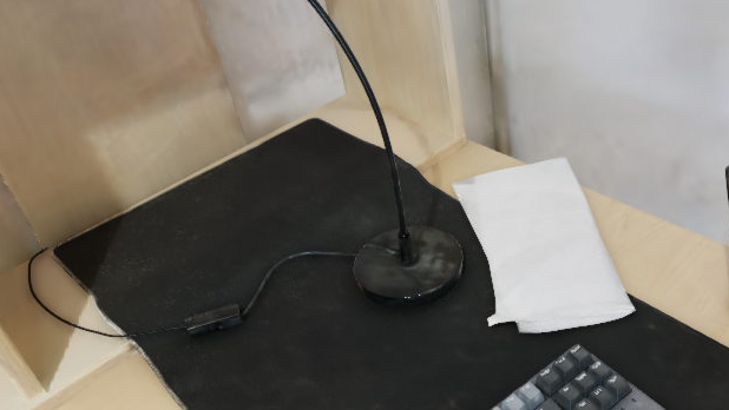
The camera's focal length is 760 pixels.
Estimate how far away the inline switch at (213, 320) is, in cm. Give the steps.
True size ≈ 5.5 cm
Edges: (186, 328), (239, 313)
Apparent size = √((239 - 186)² + (328 - 313)²) = 55 px
Distance = focal length · true size / apparent size = 760 · 5.5 / 55 = 76.0 cm
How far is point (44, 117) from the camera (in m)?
0.889
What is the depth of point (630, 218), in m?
0.887
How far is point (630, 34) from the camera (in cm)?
119.9
